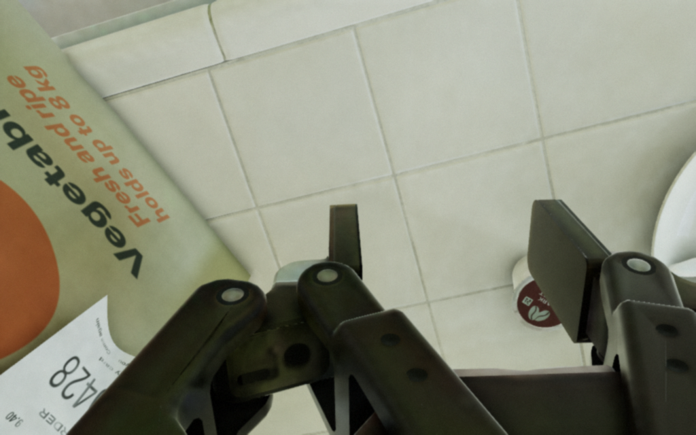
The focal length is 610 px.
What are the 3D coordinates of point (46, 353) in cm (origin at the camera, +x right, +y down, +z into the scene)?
(-14.2, 6.4, 28.7)

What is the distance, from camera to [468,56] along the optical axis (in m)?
0.42

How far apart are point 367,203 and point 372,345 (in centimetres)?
37.8

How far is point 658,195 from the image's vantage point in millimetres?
444

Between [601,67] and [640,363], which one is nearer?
[640,363]

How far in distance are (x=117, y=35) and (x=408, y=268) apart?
280 millimetres

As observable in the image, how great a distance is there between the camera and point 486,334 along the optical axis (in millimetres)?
502

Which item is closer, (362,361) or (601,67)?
(362,361)

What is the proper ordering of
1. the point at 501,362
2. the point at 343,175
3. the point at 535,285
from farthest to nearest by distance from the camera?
1. the point at 501,362
2. the point at 343,175
3. the point at 535,285

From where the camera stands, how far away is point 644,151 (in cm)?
43.3

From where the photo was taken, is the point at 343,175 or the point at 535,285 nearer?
the point at 535,285

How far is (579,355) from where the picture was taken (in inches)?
19.71

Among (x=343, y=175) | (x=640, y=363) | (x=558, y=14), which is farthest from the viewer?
(x=343, y=175)

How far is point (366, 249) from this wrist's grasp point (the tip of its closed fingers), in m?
0.31

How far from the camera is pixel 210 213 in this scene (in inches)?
19.05

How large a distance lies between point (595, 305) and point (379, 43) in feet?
1.07

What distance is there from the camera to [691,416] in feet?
0.25

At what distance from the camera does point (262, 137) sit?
0.46 m

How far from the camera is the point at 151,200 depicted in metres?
0.44

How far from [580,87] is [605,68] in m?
0.02

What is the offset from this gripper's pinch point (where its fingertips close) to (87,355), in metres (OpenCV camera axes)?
(-0.159, 0.067, 0.141)

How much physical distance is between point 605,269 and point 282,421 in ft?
1.58

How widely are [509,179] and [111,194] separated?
0.927 ft

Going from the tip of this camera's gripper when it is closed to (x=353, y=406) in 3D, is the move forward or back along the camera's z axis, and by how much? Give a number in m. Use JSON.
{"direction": "back", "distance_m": 0.070}

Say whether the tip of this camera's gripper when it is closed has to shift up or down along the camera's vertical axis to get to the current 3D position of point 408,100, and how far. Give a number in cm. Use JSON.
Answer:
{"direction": "up", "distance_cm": 8.8}

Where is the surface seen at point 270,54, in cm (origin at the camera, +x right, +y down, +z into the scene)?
(-5.5, -11.7, 43.3)

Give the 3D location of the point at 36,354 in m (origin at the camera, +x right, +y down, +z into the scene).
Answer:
(-0.145, 0.064, 0.282)
